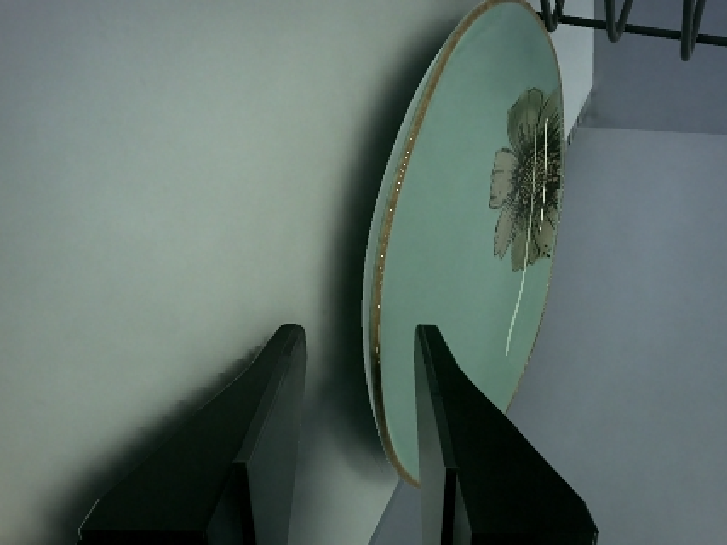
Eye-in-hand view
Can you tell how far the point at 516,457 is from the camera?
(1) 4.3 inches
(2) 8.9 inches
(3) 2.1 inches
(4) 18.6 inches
1
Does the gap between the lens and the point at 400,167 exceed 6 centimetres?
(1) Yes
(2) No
1
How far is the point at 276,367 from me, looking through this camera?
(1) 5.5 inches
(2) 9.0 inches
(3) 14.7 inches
1
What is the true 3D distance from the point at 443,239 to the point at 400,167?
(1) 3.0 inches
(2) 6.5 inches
1
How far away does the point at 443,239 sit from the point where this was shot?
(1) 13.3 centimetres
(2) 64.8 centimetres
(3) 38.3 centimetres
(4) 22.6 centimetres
4
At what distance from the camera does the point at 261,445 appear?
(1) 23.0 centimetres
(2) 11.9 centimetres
2
